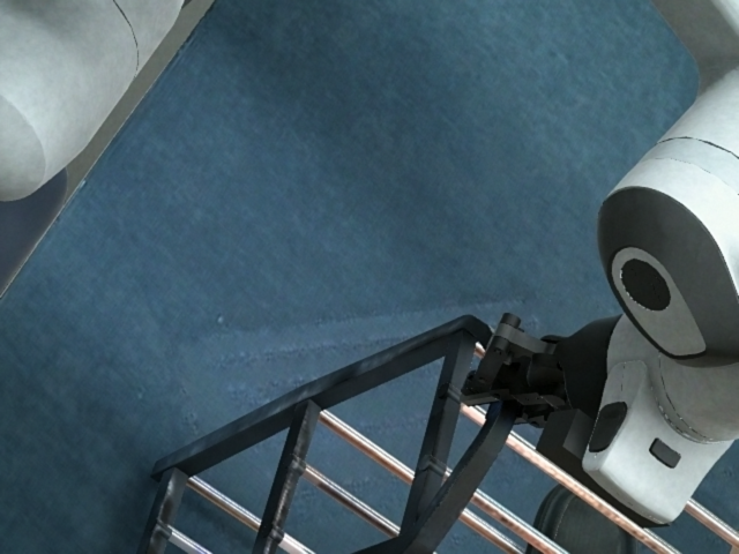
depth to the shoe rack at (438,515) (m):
1.5
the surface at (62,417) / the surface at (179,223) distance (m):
0.2
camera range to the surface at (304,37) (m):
2.2
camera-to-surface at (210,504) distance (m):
1.9
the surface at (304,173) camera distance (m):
2.1
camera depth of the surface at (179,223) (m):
2.0
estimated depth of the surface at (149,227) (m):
2.0
